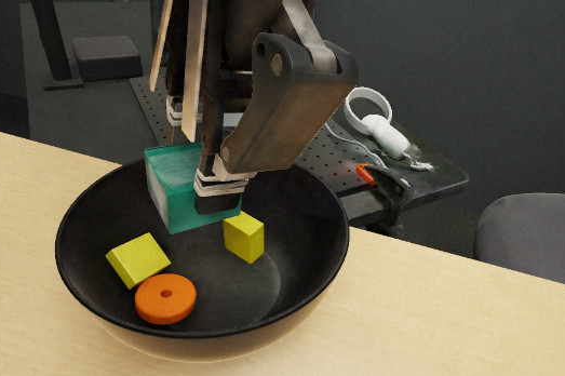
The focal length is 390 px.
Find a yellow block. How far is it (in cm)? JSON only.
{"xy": [147, 257], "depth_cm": 26.8}
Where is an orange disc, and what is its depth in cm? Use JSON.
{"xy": [153, 299], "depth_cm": 24.9}
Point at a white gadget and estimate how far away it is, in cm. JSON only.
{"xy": [386, 139], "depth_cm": 66.3}
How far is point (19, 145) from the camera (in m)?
0.39
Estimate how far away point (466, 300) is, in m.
0.30
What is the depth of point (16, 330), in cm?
24.0
